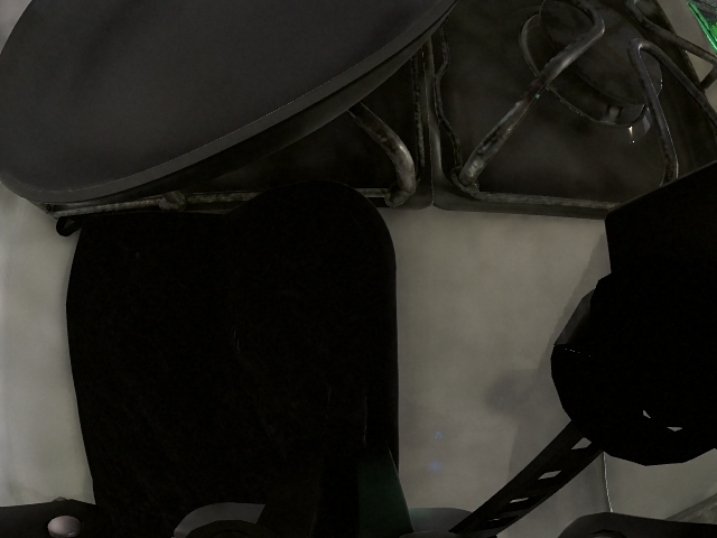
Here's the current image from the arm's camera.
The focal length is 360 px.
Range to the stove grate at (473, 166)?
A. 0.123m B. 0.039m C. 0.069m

A. 0.123m

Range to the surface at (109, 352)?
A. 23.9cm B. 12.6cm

B. 12.6cm

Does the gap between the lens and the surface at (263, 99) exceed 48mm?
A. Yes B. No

A. Yes

